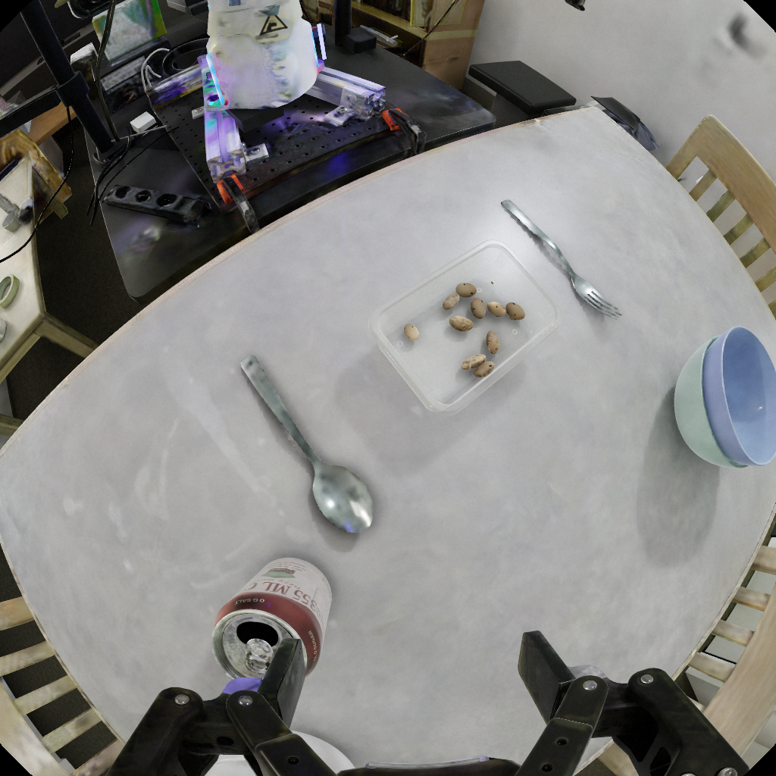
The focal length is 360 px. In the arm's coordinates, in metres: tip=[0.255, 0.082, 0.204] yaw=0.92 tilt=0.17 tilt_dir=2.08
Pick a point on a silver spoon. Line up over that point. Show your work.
Silver spoon: at (337, 485)
Where the gripper would land: (386, 561)
Error right in the picture ≈ -0.041 m
Error up in the picture ≈ 0.066 m
Picture right, in the arm's axes = (cos(yaw), sin(yaw)) = (cos(0.92), sin(0.92)) = (0.606, 0.796)
Picture up, in the arm's axes = (-sin(yaw), cos(yaw)) = (-0.796, 0.606)
Move = error right × picture right + error up × picture up = -0.041 × (0.606, 0.796) + 0.066 × (-0.796, 0.606) = (-0.077, 0.007) m
Target = tip + move = (0.255, 0.082) + (-0.077, 0.007) = (0.178, 0.089) m
Distance to move = √((-0.077)² + 0.007²) = 0.077 m
Lined up before the move (within 0.02 m)? 0.077 ≥ 0.02, so no
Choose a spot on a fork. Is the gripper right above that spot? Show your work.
Fork: at (583, 289)
Where the gripper would land: (386, 561)
Error right in the picture ≈ 0.222 m
Error up in the picture ≈ 0.267 m
Picture right, in the arm's axes = (cos(yaw), sin(yaw)) = (cos(0.92), sin(0.92)) = (0.606, 0.796)
Picture up, in the arm's axes = (-sin(yaw), cos(yaw)) = (-0.796, 0.606)
Move = error right × picture right + error up × picture up = 0.222 × (0.606, 0.796) + 0.267 × (-0.796, 0.606) = (-0.078, 0.339) m
Target = tip + move = (0.255, 0.082) + (-0.078, 0.339) = (0.177, 0.421) m
Distance to move = √((-0.078)² + 0.339²) = 0.348 m
Lined up (within 0.02 m)? 0.348 ≥ 0.02, so no
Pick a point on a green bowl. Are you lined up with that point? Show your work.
Green bowl: at (688, 408)
Where the gripper would land: (386, 561)
Error right in the picture ≈ 0.305 m
Error up in the picture ≈ 0.121 m
Picture right, in the arm's axes = (cos(yaw), sin(yaw)) = (cos(0.92), sin(0.92)) = (0.606, 0.796)
Picture up, in the arm's axes = (-sin(yaw), cos(yaw)) = (-0.796, 0.606)
Move = error right × picture right + error up × picture up = 0.305 × (0.606, 0.796) + 0.121 × (-0.796, 0.606) = (0.089, 0.316) m
Target = tip + move = (0.255, 0.082) + (0.089, 0.316) = (0.344, 0.398) m
Distance to move = √(0.089² + 0.316²) = 0.328 m
Lined up (within 0.02 m)? 0.328 ≥ 0.02, so no
